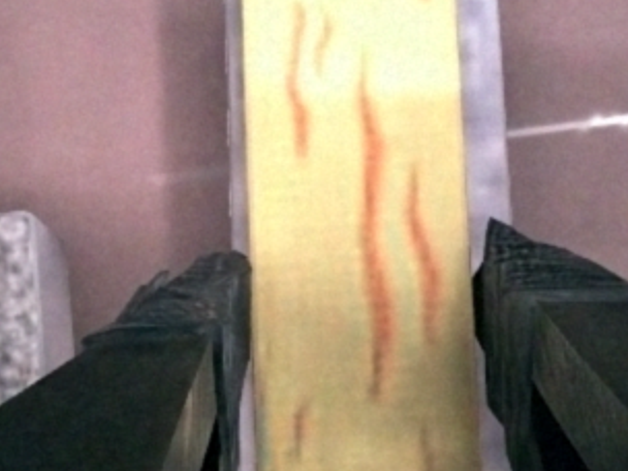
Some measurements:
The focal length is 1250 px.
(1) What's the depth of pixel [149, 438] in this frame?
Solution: 94mm
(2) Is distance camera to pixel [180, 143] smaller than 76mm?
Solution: no
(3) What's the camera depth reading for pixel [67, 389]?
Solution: 105mm
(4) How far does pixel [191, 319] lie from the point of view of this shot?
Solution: 126mm
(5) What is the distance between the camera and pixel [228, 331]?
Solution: 122mm
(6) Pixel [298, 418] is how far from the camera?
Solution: 140mm
